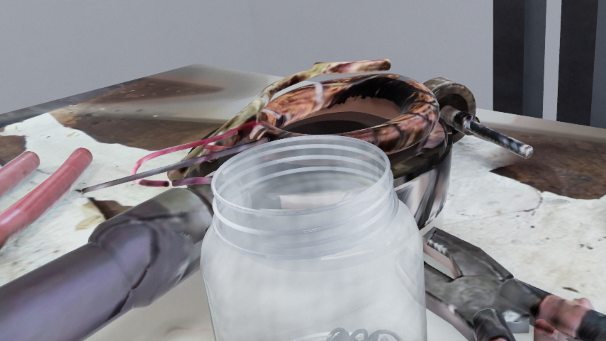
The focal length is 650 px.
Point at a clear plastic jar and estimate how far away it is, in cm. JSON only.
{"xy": [308, 298], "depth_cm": 19.5}
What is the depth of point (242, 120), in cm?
34.4
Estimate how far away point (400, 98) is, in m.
0.353
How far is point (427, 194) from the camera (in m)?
0.321
